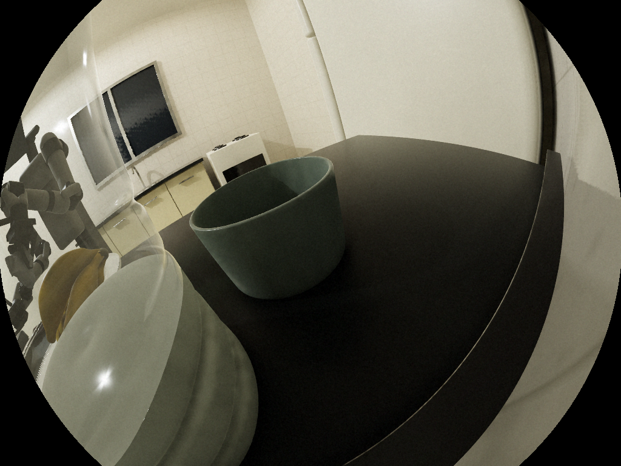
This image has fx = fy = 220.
Input: From the viewpoint of this shot, is the point at (399, 310) under 24 centimeters away? Reply YES or NO.
Output: YES
Input: Where along the depth axis is the point at (214, 249), counting from the camera (centimeters)?
Output: 10.8 centimeters
Input: What's the straight distance from the point at (214, 249) over to the point at (441, 232) (centimeters)?
Output: 14.8 centimeters
Input: What's the camera depth reading for the point at (281, 391) (centimeters)?
Output: 8.0 centimeters
Input: Estimate the true distance between the point at (312, 307) and the point at (346, 94). Report lengths in centimeters.
Output: 69.5 centimeters
Input: What's the range from the camera to the point at (346, 94) (centimeters)?
Output: 59.6 centimeters
